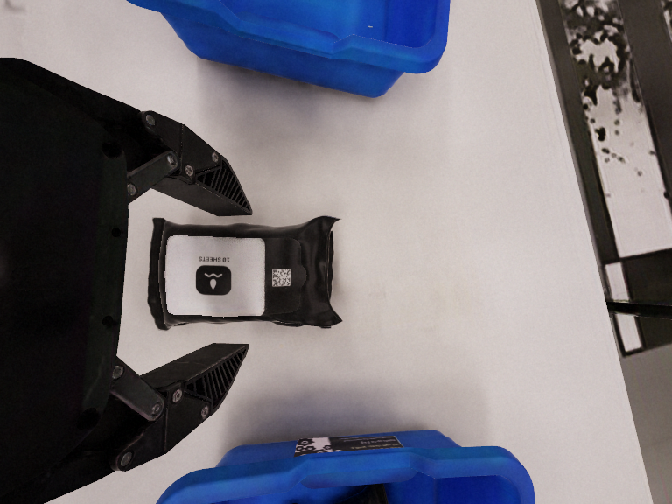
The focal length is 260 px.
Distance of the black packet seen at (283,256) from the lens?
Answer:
17.3 centimetres
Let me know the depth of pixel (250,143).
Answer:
24.0 centimetres
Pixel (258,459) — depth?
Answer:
18.2 centimetres
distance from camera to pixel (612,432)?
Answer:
27.7 centimetres
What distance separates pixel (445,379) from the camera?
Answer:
25.0 centimetres
